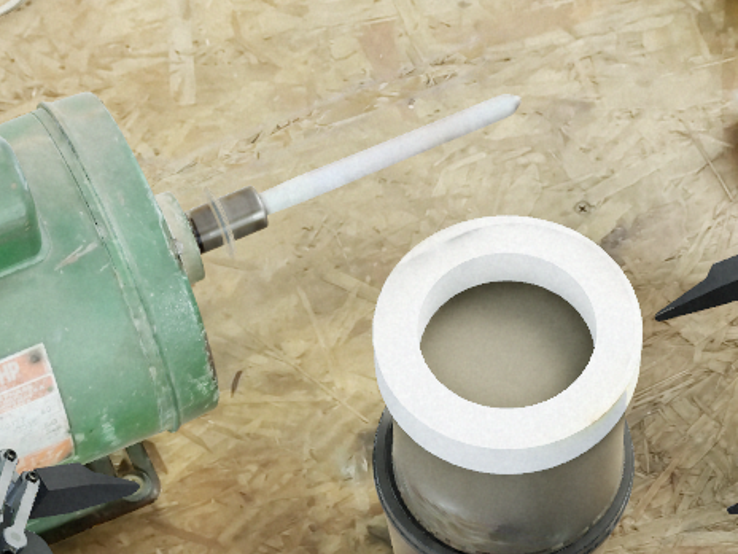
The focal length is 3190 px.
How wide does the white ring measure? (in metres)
0.1 m

